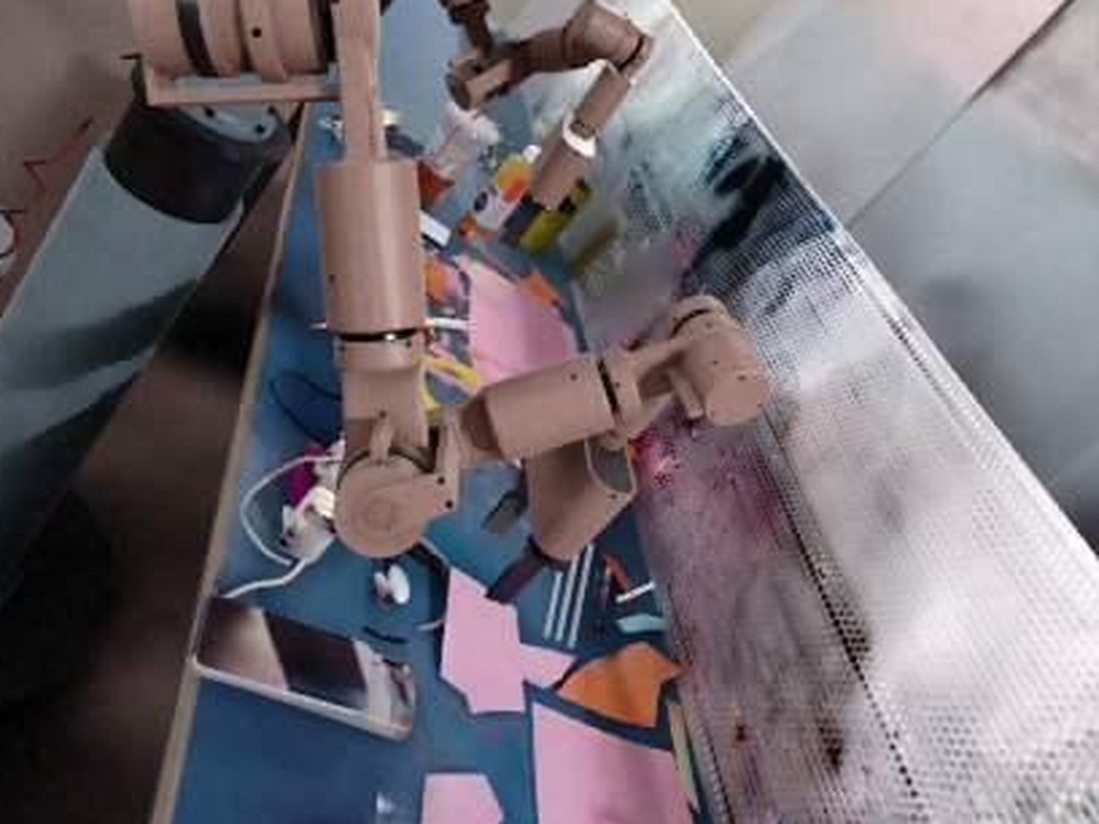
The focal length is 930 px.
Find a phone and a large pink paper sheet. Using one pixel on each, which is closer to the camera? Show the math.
Phone: at (265, 639), depth: about 79.2 cm
Large pink paper sheet: at (507, 327), depth: about 156.2 cm
Compare the depths: 79.2 < 156.2
Closer to the camera: phone
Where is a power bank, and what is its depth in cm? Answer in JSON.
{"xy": [397, 712], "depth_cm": 83.6}
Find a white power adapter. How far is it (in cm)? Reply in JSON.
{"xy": [313, 529], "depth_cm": 89.4}
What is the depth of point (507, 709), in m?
0.94
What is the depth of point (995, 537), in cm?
92.2
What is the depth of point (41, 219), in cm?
214.1
